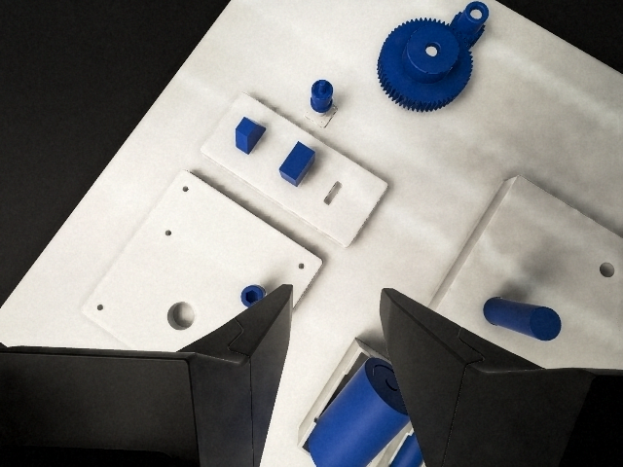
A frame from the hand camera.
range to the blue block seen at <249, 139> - 17.7 centimeters.
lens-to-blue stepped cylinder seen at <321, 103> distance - 17.7 centimeters.
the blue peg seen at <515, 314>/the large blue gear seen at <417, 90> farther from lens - The large blue gear.
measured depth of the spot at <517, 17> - 20.7 centimeters.
